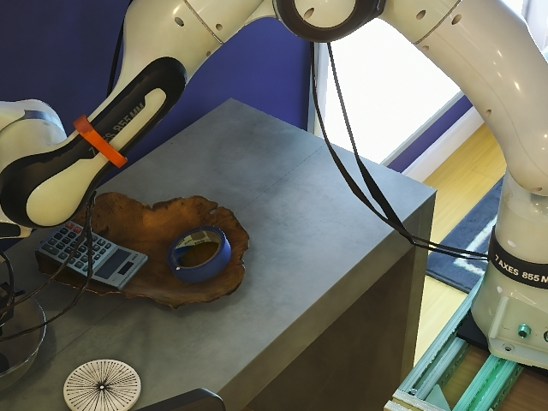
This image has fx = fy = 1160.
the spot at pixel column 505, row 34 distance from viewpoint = 1.33 m.
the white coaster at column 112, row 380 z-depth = 1.58 m.
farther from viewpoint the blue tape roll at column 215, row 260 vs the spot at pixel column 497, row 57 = The blue tape roll at column 215, row 260.
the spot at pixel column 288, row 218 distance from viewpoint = 1.87 m.
